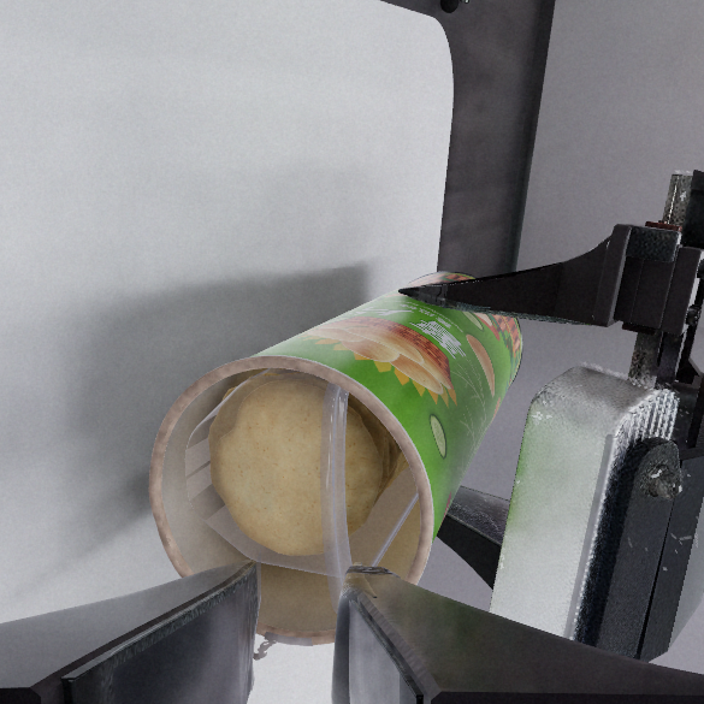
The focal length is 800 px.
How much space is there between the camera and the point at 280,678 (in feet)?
1.204

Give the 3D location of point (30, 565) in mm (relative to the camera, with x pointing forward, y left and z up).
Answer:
(200, 81, -54)

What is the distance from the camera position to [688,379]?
23.8 centimetres

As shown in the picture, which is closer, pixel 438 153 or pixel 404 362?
pixel 404 362

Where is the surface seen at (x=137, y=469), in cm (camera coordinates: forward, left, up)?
(23.5, 6.3, -3.5)

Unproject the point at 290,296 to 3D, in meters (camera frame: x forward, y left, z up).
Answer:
(0.303, 0.023, 0.021)

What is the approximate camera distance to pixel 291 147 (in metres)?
0.282

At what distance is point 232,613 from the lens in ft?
0.362

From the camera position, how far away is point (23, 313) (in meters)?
0.183

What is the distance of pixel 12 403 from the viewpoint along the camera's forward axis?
0.607 feet

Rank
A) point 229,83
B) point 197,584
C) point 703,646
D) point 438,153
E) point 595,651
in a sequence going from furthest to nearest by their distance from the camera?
point 703,646 > point 438,153 > point 229,83 > point 197,584 > point 595,651

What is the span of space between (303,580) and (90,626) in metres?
0.136

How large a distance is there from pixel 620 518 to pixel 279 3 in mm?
191

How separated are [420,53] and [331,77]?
0.095 m

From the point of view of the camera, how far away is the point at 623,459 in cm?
16.0

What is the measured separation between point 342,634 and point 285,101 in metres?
0.205

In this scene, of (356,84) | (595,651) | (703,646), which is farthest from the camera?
(703,646)

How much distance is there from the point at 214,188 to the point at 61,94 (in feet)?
0.220

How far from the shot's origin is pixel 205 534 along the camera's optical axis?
0.673ft

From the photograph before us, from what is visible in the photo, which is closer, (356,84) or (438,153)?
(356,84)

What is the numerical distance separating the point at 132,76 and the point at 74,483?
106 millimetres

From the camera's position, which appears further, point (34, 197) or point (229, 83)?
point (229, 83)

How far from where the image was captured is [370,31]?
323 mm
